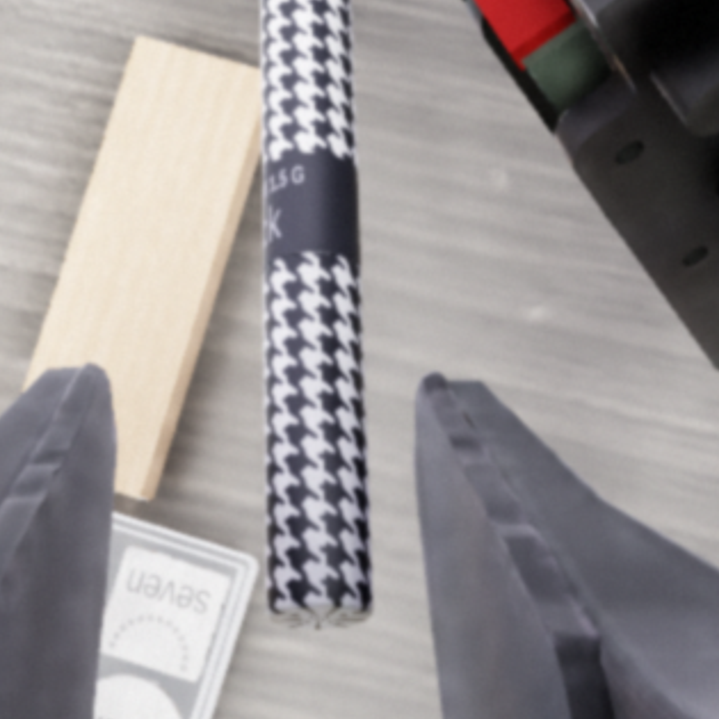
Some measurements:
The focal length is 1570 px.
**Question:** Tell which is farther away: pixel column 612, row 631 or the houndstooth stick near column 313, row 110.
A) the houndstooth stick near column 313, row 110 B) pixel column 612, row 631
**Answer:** A)

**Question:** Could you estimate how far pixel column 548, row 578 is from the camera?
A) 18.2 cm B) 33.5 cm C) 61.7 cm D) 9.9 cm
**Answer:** D)

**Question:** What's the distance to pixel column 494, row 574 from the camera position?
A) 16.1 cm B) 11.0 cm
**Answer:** B)

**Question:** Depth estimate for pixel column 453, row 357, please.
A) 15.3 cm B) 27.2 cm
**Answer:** B)

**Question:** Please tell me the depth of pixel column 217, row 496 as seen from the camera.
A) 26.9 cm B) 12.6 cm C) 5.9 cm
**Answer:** A)

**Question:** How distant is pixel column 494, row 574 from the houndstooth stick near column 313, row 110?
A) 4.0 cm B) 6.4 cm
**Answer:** B)

